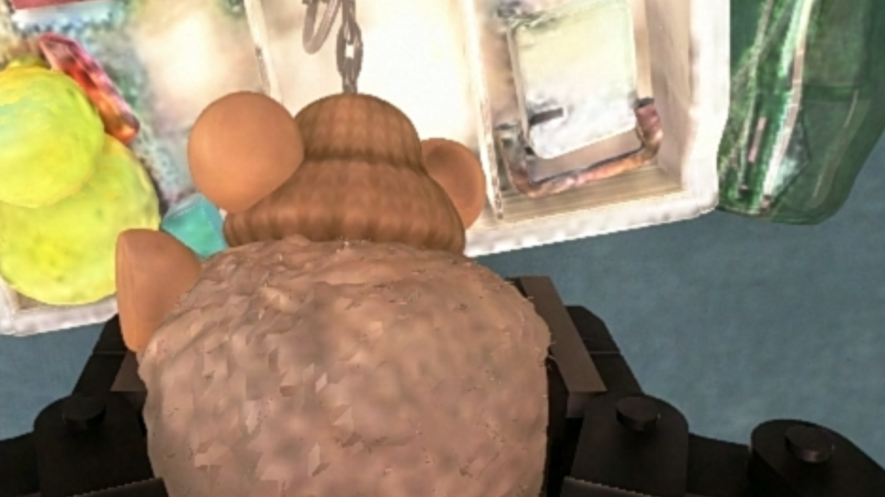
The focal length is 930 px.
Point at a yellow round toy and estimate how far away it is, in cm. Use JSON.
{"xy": [72, 191], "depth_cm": 24.6}
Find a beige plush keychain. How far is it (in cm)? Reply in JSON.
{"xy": [369, 433], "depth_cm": 10.9}
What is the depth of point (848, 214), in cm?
49.8
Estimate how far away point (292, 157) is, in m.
0.135
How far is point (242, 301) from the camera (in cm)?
11.6
